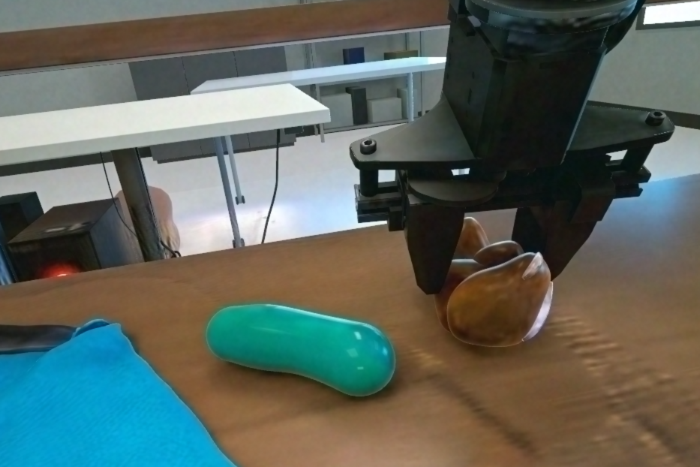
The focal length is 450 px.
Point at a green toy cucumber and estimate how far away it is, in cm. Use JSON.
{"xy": [332, 351], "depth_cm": 14.7}
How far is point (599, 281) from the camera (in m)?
0.209
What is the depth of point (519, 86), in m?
0.116
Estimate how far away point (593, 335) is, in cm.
17.3
